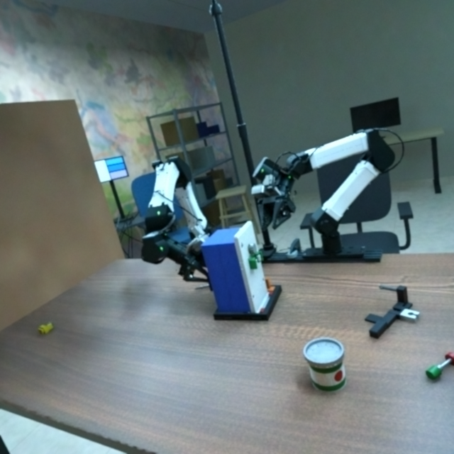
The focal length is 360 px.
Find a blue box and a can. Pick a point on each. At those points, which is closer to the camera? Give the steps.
Blue box: pixel (228, 272), depth ≈ 94.5 cm
Can: pixel (321, 350), depth ≈ 68.6 cm
Compare the depths: 68.6 < 94.5
Answer: can
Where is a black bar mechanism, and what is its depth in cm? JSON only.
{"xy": [398, 310], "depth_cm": 84.4}
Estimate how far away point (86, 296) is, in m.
1.403
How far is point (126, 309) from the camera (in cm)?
120.5
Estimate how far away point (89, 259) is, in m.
1.635
